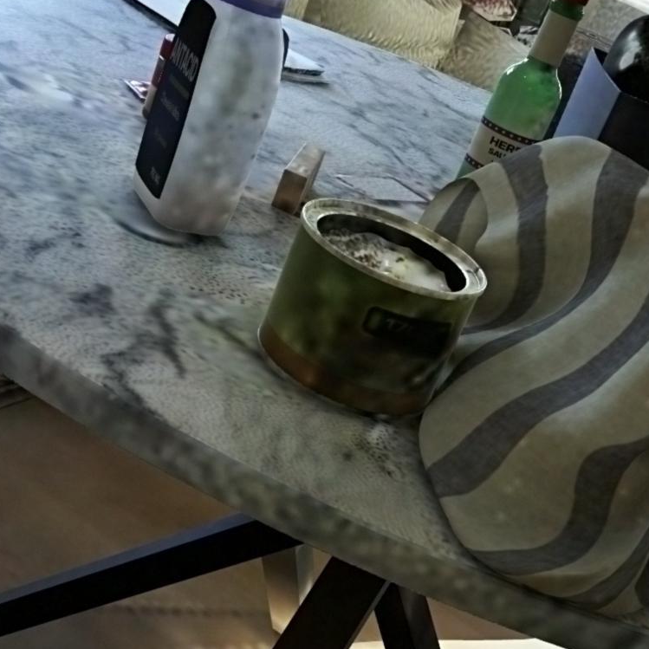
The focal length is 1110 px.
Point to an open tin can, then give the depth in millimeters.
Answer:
(350, 263), 439 millimeters

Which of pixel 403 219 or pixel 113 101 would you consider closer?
pixel 403 219

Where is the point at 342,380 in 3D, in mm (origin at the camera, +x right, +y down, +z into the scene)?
(7, 23, 456)

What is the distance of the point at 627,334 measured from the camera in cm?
43.6

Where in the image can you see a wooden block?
[295,186]

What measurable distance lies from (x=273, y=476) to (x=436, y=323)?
0.10 m

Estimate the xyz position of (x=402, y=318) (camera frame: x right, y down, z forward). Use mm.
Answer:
(31, -2, 445)

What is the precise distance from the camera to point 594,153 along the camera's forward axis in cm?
50.4

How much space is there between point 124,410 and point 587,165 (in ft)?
0.79

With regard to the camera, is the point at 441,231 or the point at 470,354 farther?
the point at 441,231

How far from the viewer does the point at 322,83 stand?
1029 millimetres

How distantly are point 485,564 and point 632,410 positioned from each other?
0.252 ft

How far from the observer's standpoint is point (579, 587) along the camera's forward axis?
15.22 inches

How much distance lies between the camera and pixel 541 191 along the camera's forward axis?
52.3cm

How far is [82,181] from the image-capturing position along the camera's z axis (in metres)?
0.58

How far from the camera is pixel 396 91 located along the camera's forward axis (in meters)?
1.14

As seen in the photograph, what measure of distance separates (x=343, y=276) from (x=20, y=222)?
164 mm

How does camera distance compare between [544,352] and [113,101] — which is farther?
[113,101]

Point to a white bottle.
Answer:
(187, 133)

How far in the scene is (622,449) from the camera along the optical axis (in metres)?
0.39

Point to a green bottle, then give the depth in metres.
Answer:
(522, 126), 0.812 metres
